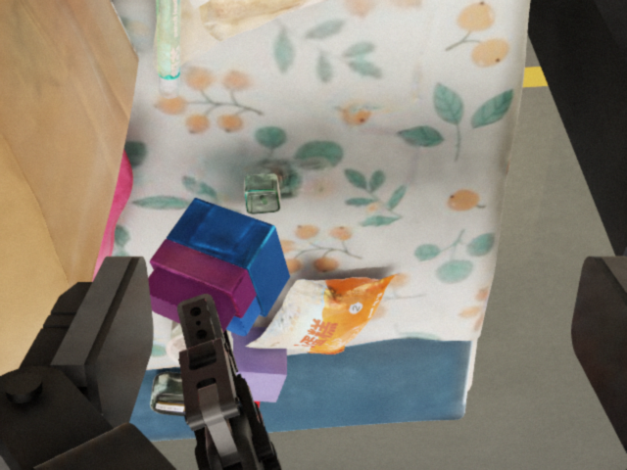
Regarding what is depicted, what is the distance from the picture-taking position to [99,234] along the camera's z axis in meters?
0.375

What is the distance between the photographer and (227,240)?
0.479m

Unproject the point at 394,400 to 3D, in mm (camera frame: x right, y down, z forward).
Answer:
(89, 182, 829)

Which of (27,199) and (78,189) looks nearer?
(27,199)

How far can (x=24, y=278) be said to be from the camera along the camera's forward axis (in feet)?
0.968

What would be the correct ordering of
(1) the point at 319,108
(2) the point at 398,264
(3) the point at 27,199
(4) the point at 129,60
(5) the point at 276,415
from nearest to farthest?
(3) the point at 27,199 → (4) the point at 129,60 → (1) the point at 319,108 → (2) the point at 398,264 → (5) the point at 276,415

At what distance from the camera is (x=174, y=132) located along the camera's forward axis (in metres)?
0.523

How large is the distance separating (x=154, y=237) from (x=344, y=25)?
242mm

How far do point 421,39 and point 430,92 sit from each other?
0.042 metres

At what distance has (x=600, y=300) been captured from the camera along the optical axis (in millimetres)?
139

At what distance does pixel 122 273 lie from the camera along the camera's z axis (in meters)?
0.137

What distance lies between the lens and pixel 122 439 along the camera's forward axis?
0.090 meters

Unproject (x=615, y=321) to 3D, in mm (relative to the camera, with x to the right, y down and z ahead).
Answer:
(53, 15, 132)

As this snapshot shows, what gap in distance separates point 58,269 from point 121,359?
19.6 cm

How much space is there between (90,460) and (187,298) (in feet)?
1.237

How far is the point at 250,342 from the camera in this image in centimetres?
69.2

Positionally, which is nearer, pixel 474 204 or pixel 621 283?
pixel 621 283
